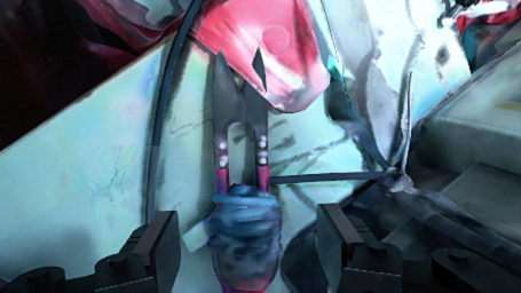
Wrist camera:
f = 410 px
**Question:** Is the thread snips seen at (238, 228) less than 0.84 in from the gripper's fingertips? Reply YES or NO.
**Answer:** NO

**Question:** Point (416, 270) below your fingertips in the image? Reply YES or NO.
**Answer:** YES.

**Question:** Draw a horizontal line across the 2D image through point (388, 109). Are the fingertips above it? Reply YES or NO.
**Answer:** NO.

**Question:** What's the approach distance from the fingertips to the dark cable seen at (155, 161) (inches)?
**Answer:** 1.4 in.

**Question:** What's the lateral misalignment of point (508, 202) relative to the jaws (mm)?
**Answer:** My estimate is 105 mm right.

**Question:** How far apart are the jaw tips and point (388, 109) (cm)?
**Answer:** Approximately 10.4 cm.

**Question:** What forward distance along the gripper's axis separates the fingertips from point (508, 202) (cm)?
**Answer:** About 1.4 cm.

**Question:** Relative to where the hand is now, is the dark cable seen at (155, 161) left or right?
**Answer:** Going by the photo, left.

